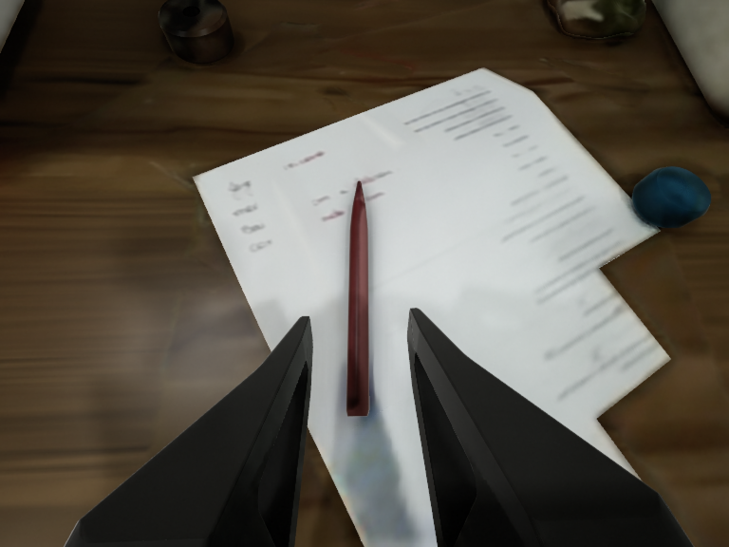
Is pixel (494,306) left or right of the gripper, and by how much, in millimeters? Should be 65 mm right.
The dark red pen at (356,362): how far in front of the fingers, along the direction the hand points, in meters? That'd be 0.008 m.
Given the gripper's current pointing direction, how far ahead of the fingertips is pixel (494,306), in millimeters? Roughly 36 mm.
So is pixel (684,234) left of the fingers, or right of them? Looks like right.
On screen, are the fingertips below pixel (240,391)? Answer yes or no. No.
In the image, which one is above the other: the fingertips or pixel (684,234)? In the image, pixel (684,234) is above the fingertips.
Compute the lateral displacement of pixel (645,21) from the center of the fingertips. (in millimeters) Close to 221 mm right.
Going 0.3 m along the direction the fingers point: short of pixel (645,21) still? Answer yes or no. No
